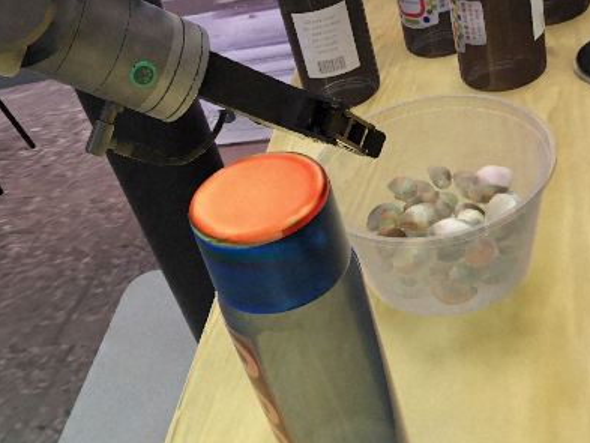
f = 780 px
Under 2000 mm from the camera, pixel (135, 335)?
Yes
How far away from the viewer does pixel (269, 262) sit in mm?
I'd estimate 307 mm.
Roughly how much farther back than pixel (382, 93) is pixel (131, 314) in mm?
Pixel (131, 314) sits 570 mm further back.
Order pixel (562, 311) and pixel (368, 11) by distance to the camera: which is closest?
Pixel (562, 311) is the nearer one.
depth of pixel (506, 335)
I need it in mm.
It's about 491 mm away.
